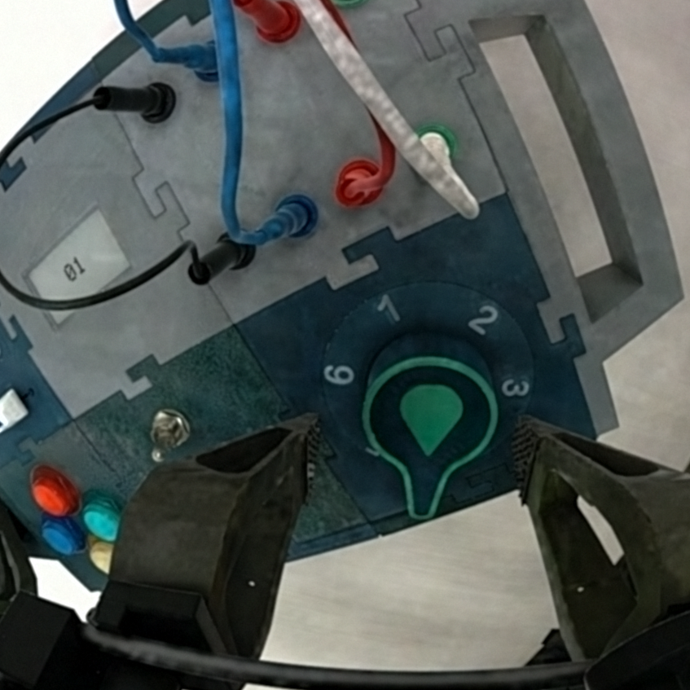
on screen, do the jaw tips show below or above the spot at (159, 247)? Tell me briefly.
The jaw tips appear below the spot at (159, 247) in the camera image.
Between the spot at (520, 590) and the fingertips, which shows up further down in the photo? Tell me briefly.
The spot at (520, 590) is further down in the photo.
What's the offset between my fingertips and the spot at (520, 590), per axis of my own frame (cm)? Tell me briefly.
Roughly 8.7 cm right, 23.5 cm down and 10.9 cm forward.
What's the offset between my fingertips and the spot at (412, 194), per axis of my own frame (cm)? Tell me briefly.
Roughly 0.1 cm left, 7.0 cm up and 2.0 cm forward.
